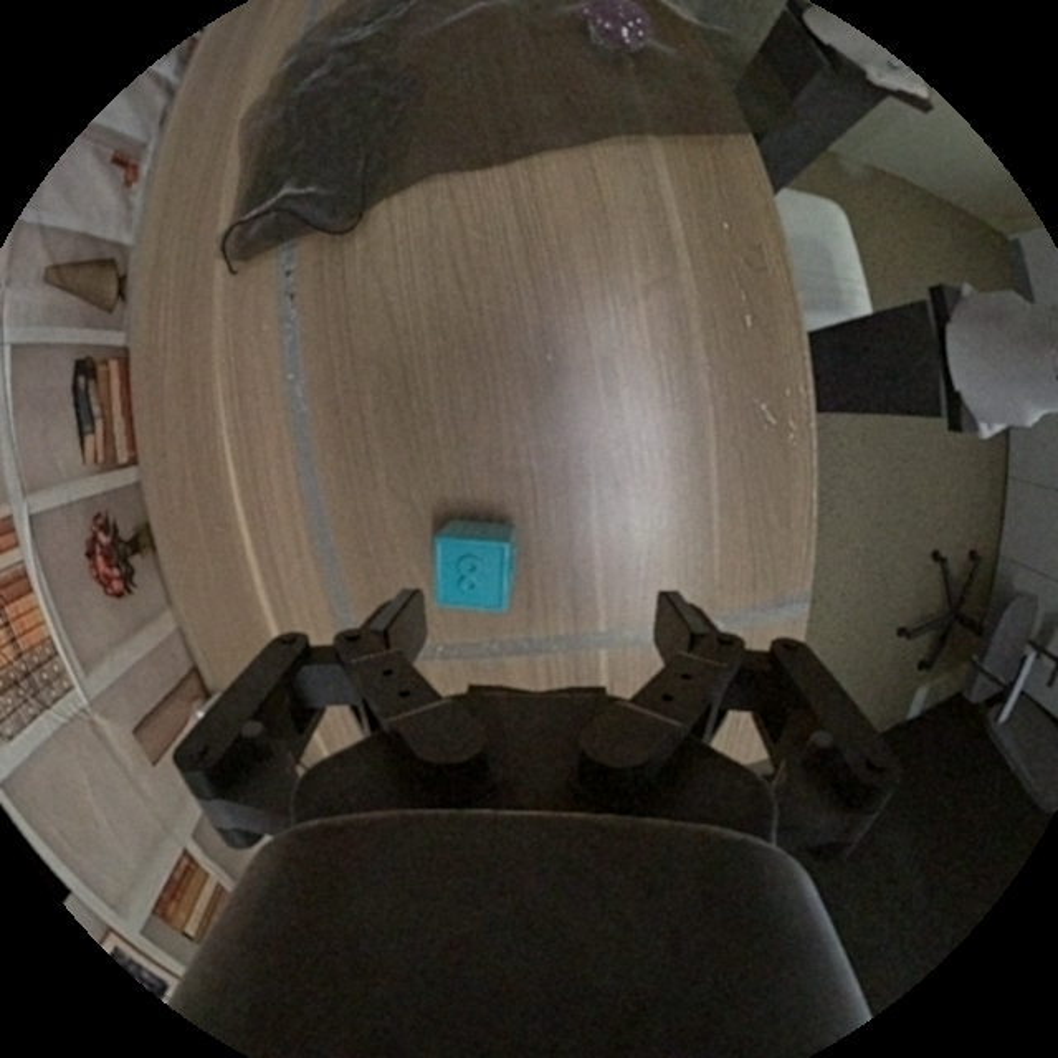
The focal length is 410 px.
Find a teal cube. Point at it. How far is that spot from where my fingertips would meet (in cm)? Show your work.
Where the fingertips would meet: pixel (540, 608), depth ~ 15.3 cm
Teal cube: pixel (485, 586), depth ~ 29.5 cm
Forward = object depth - fingertip depth = 29.5 - 15.3 = 14.2 cm
Right of the fingertips ~ -3.6 cm
Down from the fingertips ~ 1.1 cm
Total distance = sqrt(forward**2 + right**2 + down**2) = sqrt(14.2**2 + (-3.6)**2 + 1.1**2) = 14.7 cm
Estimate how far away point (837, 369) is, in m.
0.47
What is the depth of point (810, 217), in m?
0.63
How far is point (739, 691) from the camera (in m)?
0.10
